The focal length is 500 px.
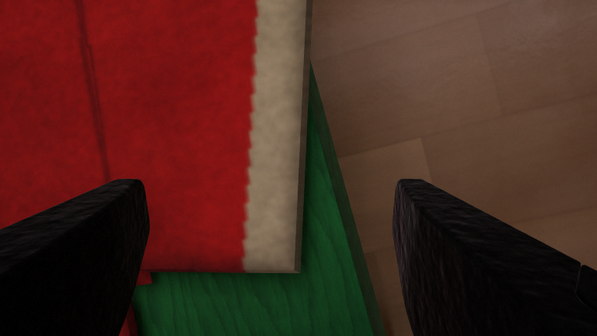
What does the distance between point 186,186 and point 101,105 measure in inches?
1.37

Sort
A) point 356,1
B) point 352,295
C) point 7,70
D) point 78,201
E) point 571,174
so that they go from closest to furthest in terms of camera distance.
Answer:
point 78,201
point 352,295
point 7,70
point 571,174
point 356,1

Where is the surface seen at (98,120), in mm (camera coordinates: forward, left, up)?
(143, 57, 14)

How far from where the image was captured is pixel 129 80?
0.460ft

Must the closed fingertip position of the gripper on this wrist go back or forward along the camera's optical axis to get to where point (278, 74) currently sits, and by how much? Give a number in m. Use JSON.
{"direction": "forward", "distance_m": 0.043}

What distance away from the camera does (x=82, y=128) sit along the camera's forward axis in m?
0.144

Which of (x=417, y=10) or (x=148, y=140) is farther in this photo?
(x=417, y=10)

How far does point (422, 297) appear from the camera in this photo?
6.9 centimetres

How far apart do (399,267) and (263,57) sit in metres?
0.072

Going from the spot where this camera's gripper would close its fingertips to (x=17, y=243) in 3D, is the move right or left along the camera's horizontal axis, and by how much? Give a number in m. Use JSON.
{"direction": "left", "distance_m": 0.027}

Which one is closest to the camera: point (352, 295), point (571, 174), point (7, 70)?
point (352, 295)

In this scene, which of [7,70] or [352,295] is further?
[7,70]

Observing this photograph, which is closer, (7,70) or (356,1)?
(7,70)

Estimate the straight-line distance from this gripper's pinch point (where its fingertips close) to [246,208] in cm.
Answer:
4.6

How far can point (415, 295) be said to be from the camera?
0.072m

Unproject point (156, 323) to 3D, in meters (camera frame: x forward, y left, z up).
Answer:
(0.143, 0.041, -0.044)

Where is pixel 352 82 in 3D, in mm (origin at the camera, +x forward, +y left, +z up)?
(233, -25, 40)

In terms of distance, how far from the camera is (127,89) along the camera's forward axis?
5.52 inches

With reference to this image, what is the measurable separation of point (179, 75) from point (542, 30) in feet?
0.527

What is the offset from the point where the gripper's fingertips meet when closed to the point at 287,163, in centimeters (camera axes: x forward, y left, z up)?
(4.2, -0.2, 0.9)

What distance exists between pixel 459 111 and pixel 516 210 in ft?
0.162

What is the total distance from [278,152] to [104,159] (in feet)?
0.169

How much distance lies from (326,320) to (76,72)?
0.325 ft

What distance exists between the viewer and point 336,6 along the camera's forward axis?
23.5cm

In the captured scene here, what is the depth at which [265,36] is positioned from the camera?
5.13 inches

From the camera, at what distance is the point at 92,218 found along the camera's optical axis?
0.065 m

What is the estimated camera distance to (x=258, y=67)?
0.429 ft
